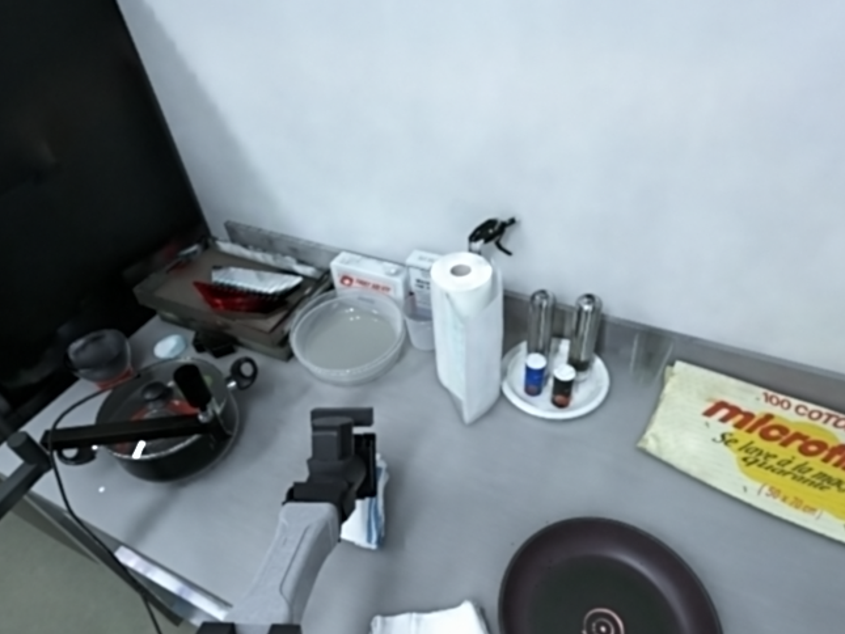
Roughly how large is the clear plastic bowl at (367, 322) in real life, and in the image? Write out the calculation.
Real size ~ 25.3 cm
Edges: (300, 360), (400, 310)
Apparent size = sqrt((400 - 300)**2 + (360 - 310)**2) = 112 px
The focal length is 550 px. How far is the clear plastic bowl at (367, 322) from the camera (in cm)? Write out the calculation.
Distance = focal length * real size / apparent size = 550 * 25.3 / 112 = 124.2 cm
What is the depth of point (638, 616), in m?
0.84
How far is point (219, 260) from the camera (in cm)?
149.1
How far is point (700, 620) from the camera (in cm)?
81.4
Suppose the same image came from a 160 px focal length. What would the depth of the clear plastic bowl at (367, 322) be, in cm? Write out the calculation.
Distance = focal length * real size / apparent size = 160 * 25.3 / 112 = 36.1 cm
